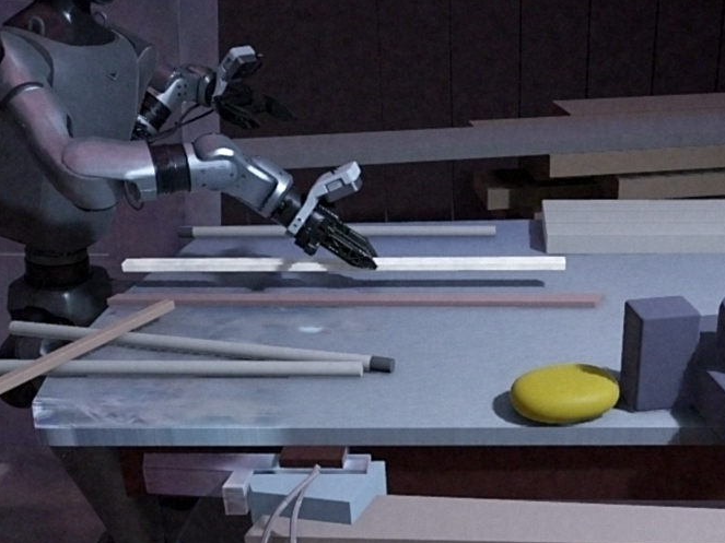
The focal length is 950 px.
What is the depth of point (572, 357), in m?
1.029
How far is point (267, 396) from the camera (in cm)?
95.8
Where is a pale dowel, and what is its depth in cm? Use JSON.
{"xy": [196, 367], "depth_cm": 99.1}
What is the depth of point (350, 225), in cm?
146.9
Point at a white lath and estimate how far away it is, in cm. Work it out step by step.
Position in the image: (529, 263)
Edges: (122, 265), (565, 263)
Apparent size = √((565 − 122)² + (265 − 263)²) = 443 px
Real size ≈ 55.9 cm
Depth = focal length × real size ÷ apparent size = 950 × 55.9 ÷ 443 = 119.9 cm
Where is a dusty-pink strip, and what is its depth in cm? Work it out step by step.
Position in the image: (582, 298)
Edges: (107, 299), (604, 299)
Apparent size = 604 − 107 = 497 px
Real size ≈ 61.4 cm
Depth = focal length × real size ÷ apparent size = 950 × 61.4 ÷ 497 = 117.4 cm
